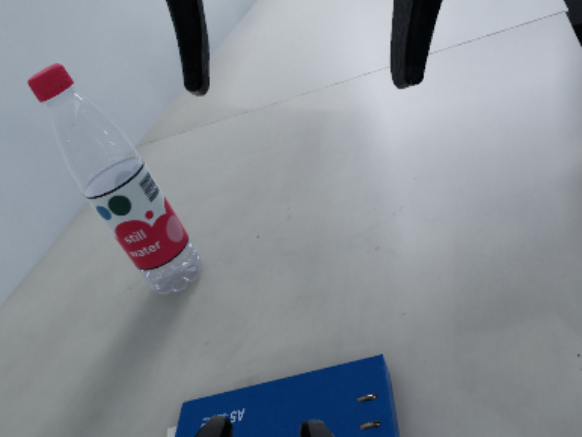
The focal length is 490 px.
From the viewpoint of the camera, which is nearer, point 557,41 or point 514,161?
point 514,161

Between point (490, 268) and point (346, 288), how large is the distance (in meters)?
0.11

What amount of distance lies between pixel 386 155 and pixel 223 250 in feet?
0.67

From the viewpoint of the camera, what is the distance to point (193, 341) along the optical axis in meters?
0.42

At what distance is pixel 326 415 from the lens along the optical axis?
0.29m

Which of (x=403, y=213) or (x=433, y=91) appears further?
(x=433, y=91)

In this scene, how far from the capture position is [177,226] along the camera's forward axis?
473 mm

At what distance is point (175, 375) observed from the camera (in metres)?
0.39

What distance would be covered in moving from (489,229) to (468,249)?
0.03 m

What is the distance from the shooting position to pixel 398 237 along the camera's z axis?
437mm

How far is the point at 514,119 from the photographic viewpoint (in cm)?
52.3

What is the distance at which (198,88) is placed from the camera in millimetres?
171

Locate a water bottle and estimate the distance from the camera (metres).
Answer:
(159, 237), 0.455 metres

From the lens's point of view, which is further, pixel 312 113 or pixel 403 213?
pixel 312 113

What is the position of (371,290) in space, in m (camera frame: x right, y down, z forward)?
(0.063, 0.060, 0.395)

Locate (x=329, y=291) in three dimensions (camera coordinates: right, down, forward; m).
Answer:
(0.031, 0.064, 0.411)

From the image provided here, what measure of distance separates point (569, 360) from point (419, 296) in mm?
107

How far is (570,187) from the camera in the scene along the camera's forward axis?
413mm
